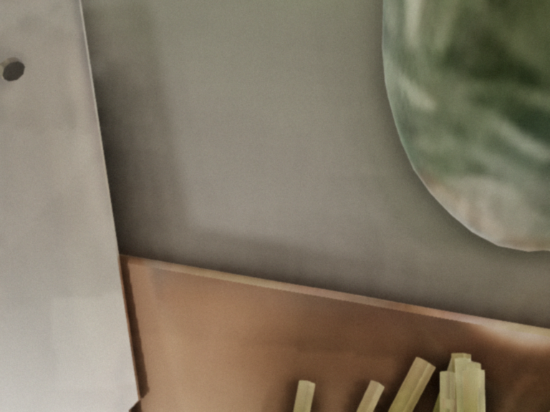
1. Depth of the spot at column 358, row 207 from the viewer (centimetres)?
approximately 16.6cm
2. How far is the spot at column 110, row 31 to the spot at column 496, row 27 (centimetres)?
approximately 10.7cm
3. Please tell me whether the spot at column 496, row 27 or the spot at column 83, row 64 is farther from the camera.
the spot at column 83, row 64
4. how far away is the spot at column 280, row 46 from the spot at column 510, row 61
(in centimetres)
approximately 7.6cm
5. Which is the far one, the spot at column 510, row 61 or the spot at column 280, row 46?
the spot at column 280, row 46
